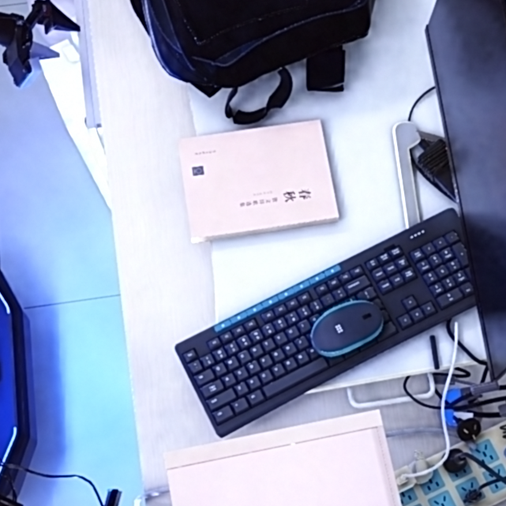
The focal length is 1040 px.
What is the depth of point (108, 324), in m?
2.31
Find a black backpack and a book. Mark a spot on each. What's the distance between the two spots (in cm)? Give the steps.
Black backpack: pixel (234, 16), depth ≈ 150.9 cm
Book: pixel (227, 181), depth ≈ 154.0 cm
Gap across the image ≈ 23.7 cm
Depth gap = 154.0 − 150.9 = 3.1 cm
Straight-line distance = √(gap across the image² + depth gap²) = √(23.7² + 3.1²) = 23.9 cm
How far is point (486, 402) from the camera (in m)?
1.49
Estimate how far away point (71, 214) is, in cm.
240.2
